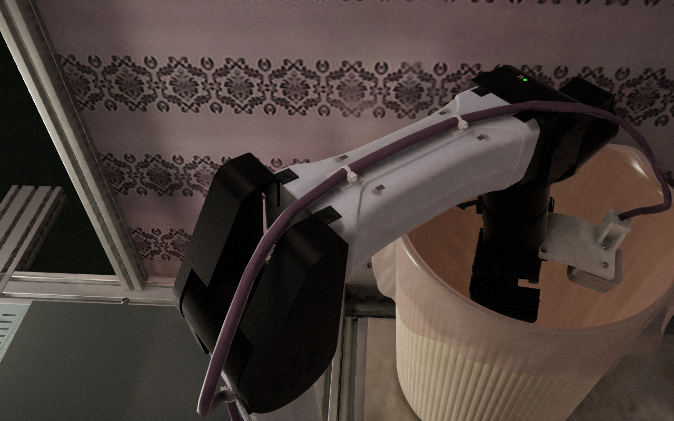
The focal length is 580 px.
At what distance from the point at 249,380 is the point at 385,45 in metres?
0.37

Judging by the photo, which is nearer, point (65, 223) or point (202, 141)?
point (202, 141)

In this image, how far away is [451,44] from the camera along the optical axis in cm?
56.1

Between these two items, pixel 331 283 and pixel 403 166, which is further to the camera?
pixel 403 166

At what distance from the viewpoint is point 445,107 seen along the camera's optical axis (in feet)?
1.29

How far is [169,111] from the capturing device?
641mm

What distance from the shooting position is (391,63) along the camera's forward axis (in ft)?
1.90

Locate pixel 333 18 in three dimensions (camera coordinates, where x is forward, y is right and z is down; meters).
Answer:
(0.548, -0.004, -0.183)

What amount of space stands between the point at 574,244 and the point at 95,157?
538 millimetres

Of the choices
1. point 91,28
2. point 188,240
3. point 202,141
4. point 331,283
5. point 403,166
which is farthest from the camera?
point 188,240

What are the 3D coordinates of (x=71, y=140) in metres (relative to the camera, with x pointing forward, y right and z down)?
(0.644, -0.297, -0.078)

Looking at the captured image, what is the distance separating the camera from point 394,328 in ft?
2.61

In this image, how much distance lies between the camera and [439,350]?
1.805 ft

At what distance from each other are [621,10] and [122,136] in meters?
0.54

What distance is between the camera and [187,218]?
76.9 cm

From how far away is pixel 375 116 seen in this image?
2.060ft

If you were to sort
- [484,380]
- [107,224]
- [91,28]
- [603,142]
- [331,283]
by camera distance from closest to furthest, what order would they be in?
[331,283] → [603,142] → [484,380] → [91,28] → [107,224]

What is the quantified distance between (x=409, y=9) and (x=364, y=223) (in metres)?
0.30

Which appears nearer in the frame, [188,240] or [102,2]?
[102,2]

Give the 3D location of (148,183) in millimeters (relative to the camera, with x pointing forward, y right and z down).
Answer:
(726, -238, -34)

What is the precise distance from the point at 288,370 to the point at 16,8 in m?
0.44

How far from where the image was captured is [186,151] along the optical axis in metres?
0.68

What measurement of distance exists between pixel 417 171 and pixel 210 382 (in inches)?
6.48
